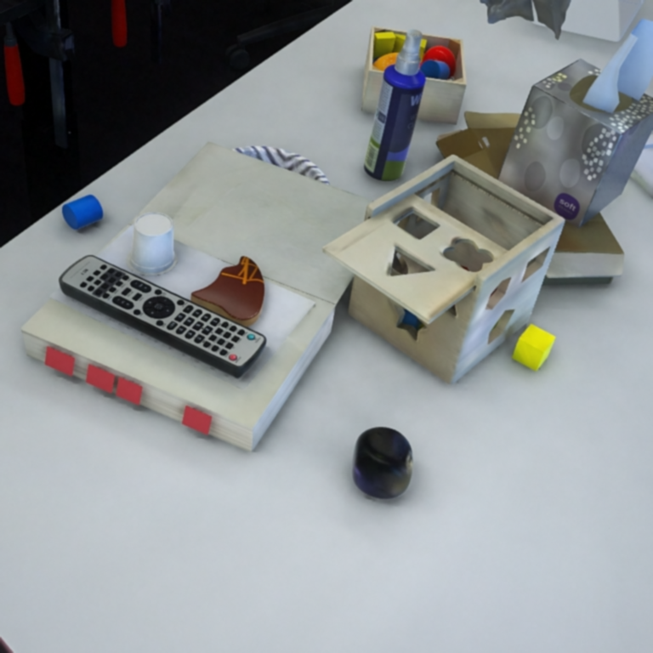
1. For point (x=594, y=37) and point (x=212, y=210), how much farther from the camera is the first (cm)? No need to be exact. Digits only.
52
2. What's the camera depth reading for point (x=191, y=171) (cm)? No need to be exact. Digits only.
109
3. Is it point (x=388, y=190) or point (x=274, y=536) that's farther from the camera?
point (x=388, y=190)
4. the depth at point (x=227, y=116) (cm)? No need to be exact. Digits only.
126
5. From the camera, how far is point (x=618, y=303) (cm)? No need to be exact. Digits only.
108
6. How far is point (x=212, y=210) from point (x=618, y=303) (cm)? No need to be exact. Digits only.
46
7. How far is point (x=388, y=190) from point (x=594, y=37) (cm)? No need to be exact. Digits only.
60
